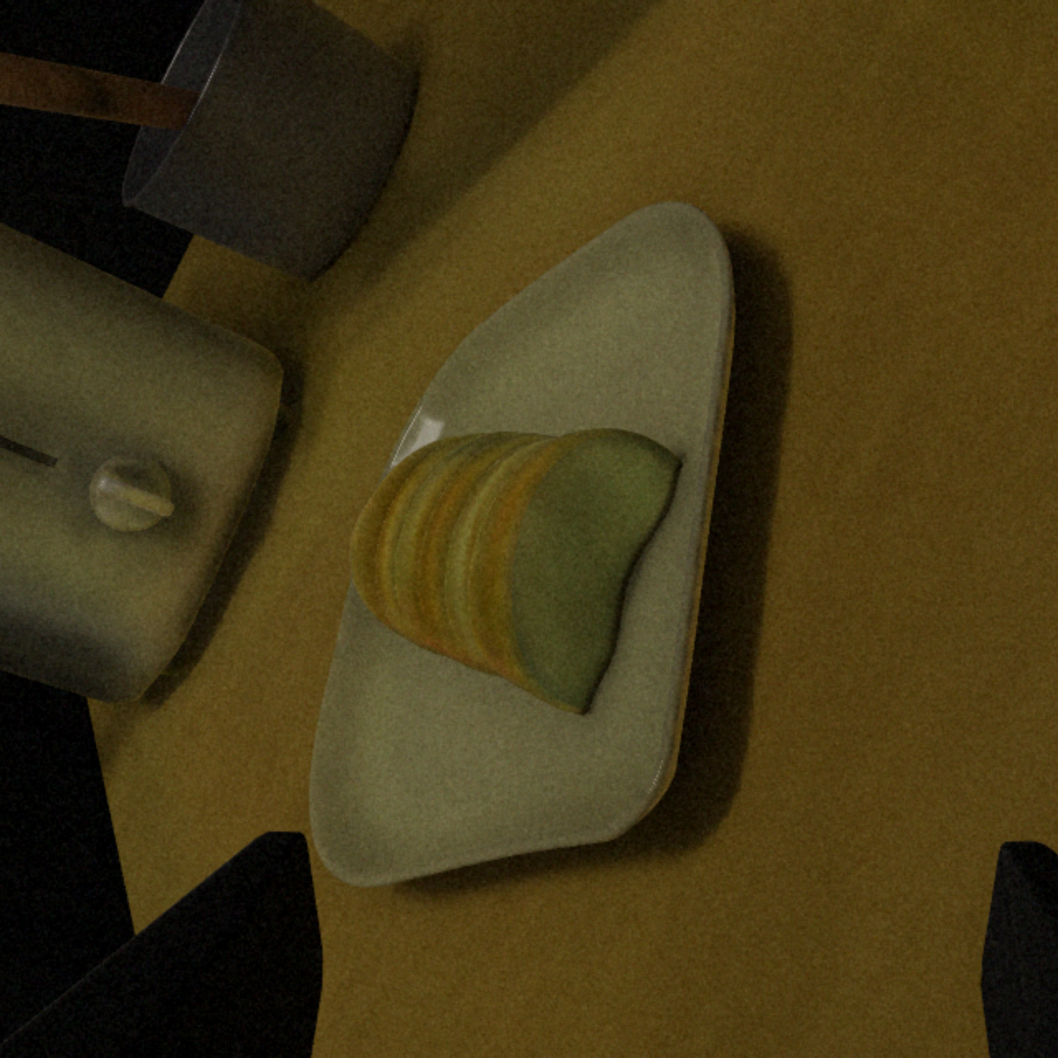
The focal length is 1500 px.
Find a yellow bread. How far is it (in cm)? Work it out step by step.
Pixel: (465, 544)
Edges: (457, 660), (543, 435)
Size in pixels = √((543 − 457)² + (660 − 435)²) = 241 px
True size ≈ 5.1 cm
Depth = focal length × true size ÷ size in pixels = 1500 × 5.1 ÷ 241 = 31.7 cm
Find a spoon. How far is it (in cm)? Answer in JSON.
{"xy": [106, 91], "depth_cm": 46.4}
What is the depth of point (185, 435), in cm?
49.1
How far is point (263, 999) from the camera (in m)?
0.10
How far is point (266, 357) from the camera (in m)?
0.53
